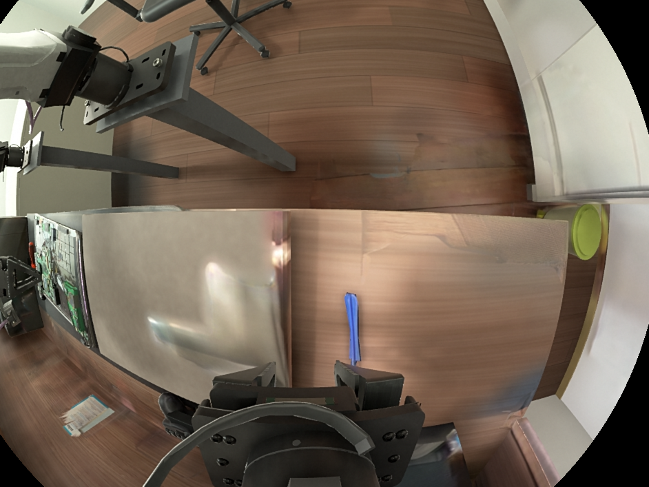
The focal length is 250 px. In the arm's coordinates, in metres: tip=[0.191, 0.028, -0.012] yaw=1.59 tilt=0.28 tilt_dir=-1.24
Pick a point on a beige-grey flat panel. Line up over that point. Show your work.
Beige-grey flat panel: pixel (159, 311)
Going straight down, the gripper lands at: (318, 337)
Gap right in the image: about -0.185 m
Gap up in the image: about 0.010 m
Image right, in the arm's axes = (cos(yaw), sin(yaw)) = (cos(1.59), sin(1.59)) = (-0.019, 1.000)
Image up, in the arm's axes = (-sin(yaw), cos(yaw)) = (-1.000, -0.019)
Move = gap right * image right + gap up * image up = -0.185 * (-0.019, 1.000) + 0.010 * (-1.000, -0.019) = (-0.006, -0.185) m
Goal = tip + move = (0.191, 0.028) + (-0.006, -0.185) = (0.185, -0.157) m
Length of the move = sqrt((-0.006)^2 + (-0.185)^2) = 0.185 m
Lined up already (within 0.02 m)? 0.185 >= 0.02, so no
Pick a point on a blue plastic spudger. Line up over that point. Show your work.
Blue plastic spudger: pixel (351, 300)
Going straight down, the gripper lands at: (318, 337)
Gap right in the image: about 0.030 m
Gap up in the image: about 0.043 m
Image right, in the arm's axes = (cos(yaw), sin(yaw)) = (cos(1.59), sin(1.59)) = (-0.019, 1.000)
Image up, in the arm's axes = (-sin(yaw), cos(yaw)) = (-1.000, -0.019)
Move = gap right * image right + gap up * image up = 0.030 * (-0.019, 1.000) + 0.043 * (-1.000, -0.019) = (-0.044, 0.029) m
Goal = tip + move = (0.191, 0.028) + (-0.044, 0.029) = (0.147, 0.057) m
Length of the move = sqrt((-0.044)^2 + 0.029^2) = 0.053 m
Lined up already (within 0.02 m)? 0.053 >= 0.02, so no
